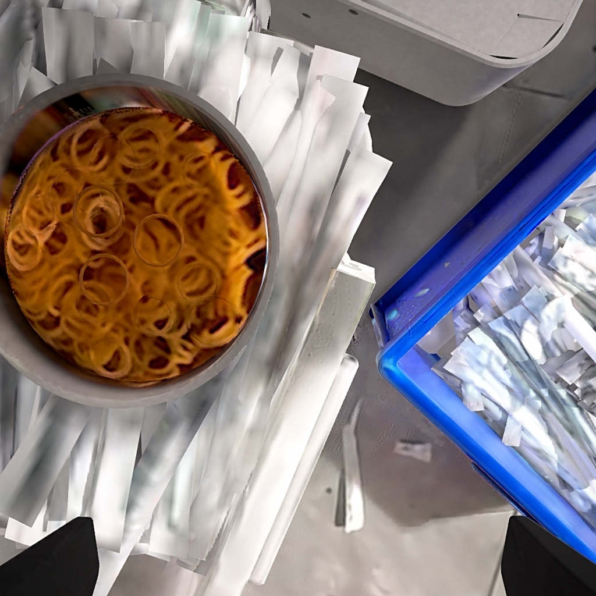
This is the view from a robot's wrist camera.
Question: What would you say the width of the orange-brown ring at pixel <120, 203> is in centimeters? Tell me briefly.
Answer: About 2.1 centimetres across.

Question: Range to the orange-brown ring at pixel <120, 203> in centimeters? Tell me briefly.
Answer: Depth: 21.7 centimetres.

